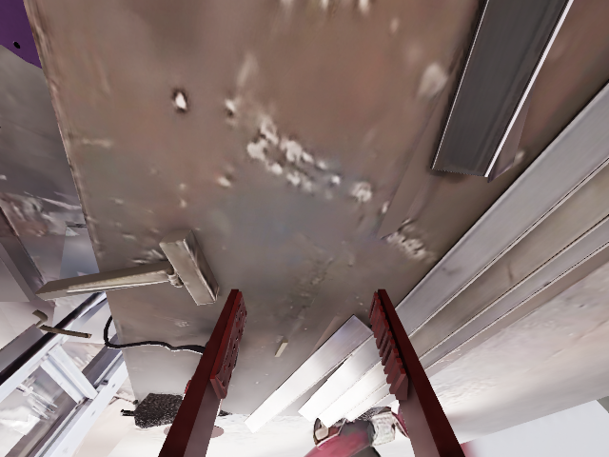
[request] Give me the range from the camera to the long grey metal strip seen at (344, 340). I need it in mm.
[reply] 354 mm
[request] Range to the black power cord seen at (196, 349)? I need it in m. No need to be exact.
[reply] 0.28 m
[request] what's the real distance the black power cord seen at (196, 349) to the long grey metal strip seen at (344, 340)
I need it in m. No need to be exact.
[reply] 0.22 m
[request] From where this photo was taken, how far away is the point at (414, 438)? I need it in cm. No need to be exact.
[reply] 8 cm
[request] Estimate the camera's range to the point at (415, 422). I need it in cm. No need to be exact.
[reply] 8 cm
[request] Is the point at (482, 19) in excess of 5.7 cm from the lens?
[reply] yes
